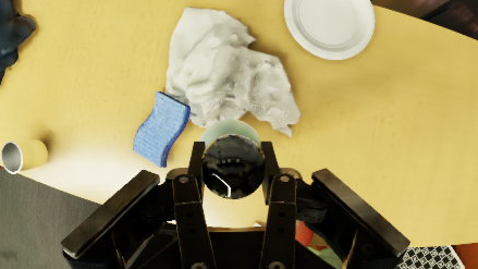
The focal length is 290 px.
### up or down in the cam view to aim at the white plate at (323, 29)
Up

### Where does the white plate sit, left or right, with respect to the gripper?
Right

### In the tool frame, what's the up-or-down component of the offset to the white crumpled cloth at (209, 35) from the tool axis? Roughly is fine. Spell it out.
Three centimetres up

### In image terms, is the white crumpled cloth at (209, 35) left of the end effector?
Yes

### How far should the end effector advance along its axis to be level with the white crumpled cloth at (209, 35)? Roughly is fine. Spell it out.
Thirty-one centimetres

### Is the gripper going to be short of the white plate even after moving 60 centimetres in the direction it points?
No

